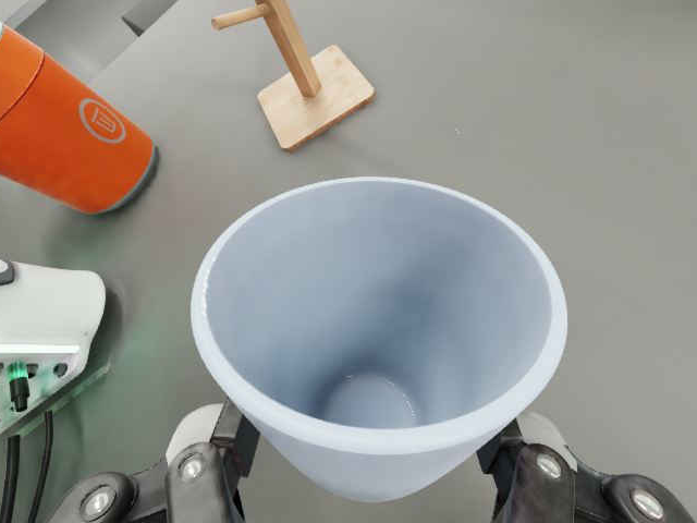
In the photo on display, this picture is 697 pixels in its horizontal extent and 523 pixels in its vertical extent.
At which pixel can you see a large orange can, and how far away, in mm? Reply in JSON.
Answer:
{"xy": [70, 144], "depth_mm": 423}

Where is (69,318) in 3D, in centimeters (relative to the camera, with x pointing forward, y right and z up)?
(36.7, -33.7, -7.0)

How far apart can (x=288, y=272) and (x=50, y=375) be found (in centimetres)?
46.0

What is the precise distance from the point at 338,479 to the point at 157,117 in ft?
2.445

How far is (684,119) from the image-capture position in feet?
0.884

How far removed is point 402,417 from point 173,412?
1.054 feet

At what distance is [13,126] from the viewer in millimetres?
379

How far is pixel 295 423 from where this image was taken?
4.0 cm

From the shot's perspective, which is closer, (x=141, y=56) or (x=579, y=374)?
(x=579, y=374)

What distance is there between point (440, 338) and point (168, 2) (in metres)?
1.464

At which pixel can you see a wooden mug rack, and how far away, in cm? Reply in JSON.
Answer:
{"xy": [321, 80], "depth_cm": 46.0}

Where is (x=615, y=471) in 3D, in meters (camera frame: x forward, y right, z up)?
(0.201, 0.194, -0.152)

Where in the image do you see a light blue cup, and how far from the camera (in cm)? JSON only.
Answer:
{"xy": [354, 320], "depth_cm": 13.3}

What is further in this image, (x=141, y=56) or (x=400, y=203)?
(x=141, y=56)

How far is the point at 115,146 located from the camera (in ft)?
1.538

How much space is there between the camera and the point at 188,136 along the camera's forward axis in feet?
1.771

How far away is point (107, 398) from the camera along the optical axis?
0.381 m

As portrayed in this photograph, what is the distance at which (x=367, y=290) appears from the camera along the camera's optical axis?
123 millimetres

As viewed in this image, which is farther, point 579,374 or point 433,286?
point 579,374

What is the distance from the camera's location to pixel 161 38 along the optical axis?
2.427 feet
